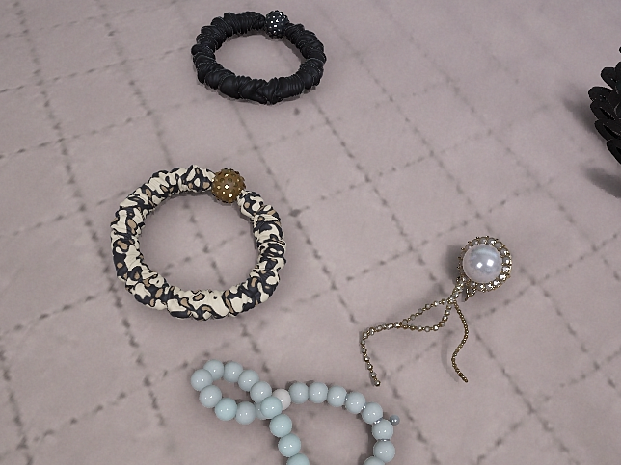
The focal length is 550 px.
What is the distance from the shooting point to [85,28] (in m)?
0.250

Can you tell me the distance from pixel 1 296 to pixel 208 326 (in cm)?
6.4

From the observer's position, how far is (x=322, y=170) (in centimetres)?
21.7

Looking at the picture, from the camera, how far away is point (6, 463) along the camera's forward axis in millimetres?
142

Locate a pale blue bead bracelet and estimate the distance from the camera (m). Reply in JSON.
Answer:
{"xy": [215, 368], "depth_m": 0.154}

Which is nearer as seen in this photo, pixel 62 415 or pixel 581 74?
pixel 62 415

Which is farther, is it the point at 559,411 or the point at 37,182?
the point at 37,182

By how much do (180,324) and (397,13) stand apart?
20.7cm

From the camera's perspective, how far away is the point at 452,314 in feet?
0.606

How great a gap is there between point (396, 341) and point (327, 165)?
0.257 ft

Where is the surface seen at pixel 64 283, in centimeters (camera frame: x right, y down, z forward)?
(-7.8, 1.6, 17.5)

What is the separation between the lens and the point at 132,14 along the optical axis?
261 mm

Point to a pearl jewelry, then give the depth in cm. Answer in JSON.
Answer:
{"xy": [480, 256], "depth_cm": 17.7}

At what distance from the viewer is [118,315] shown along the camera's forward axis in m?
0.171

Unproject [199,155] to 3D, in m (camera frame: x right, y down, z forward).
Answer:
(-0.043, -0.030, 0.214)

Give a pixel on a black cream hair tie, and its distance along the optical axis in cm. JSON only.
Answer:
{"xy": [172, 298], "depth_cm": 16.8}

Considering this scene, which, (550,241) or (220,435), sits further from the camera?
(550,241)

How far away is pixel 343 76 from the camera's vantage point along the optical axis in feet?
0.827

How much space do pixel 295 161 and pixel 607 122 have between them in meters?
0.143

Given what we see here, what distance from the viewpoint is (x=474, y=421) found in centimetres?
16.3
